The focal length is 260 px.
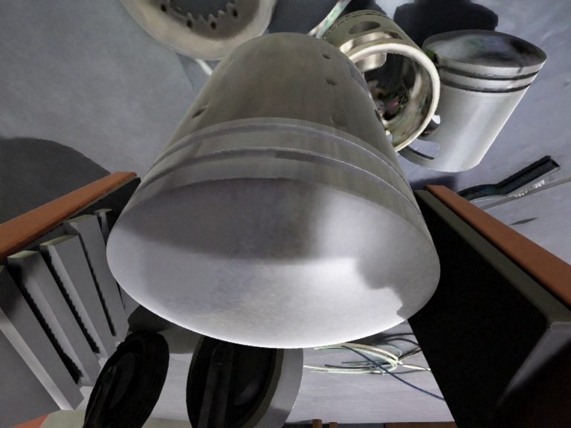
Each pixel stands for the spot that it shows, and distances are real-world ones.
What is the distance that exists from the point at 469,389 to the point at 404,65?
0.526 feet

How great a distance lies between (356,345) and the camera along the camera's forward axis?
1.985 ft

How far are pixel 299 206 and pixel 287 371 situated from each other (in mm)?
338

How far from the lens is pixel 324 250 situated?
33 millimetres

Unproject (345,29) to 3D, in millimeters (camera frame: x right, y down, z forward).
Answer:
(30, -93, 132)

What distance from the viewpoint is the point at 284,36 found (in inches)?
2.61

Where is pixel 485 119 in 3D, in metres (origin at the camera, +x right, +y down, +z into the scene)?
(0.104, -0.049, 0.137)

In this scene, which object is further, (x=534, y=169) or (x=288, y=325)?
(x=534, y=169)

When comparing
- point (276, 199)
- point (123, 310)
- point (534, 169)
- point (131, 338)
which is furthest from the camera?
point (131, 338)

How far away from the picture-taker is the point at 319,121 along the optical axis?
0.124 feet

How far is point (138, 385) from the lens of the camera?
453mm

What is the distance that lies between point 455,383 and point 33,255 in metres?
0.061

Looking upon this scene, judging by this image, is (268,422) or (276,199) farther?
(268,422)

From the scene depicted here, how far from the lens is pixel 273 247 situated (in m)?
0.032

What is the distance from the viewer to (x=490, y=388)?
0.033 metres

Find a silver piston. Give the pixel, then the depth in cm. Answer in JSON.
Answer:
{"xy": [346, 247], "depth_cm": 3.3}

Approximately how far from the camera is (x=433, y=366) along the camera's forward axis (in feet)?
0.152

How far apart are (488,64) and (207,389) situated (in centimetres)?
41.2
